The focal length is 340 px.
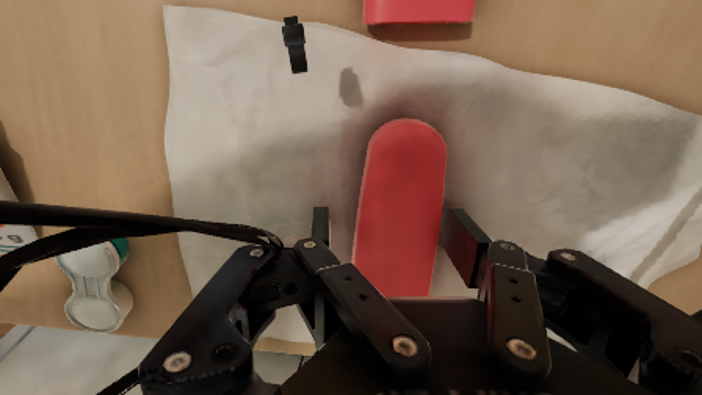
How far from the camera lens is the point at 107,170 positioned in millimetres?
155

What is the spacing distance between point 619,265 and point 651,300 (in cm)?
12.2

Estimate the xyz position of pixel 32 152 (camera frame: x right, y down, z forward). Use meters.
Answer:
(-0.152, -0.021, 0.149)

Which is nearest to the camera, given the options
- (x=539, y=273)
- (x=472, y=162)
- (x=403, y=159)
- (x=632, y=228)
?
(x=539, y=273)

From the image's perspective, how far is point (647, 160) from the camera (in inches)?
6.79

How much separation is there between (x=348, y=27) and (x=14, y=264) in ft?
0.43

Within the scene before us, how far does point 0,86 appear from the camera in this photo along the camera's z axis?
136 mm

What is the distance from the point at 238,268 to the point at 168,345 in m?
0.03

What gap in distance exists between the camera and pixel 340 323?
10.3 cm

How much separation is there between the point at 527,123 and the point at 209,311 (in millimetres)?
153

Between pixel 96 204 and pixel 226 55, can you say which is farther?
pixel 96 204

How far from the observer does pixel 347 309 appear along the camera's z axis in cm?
8.3

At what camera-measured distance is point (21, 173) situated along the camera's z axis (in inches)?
5.99

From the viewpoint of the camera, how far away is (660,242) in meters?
0.20

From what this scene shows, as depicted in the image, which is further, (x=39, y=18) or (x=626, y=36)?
(x=626, y=36)

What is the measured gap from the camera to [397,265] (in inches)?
6.51

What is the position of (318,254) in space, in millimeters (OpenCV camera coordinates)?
(-12, 20, 114)
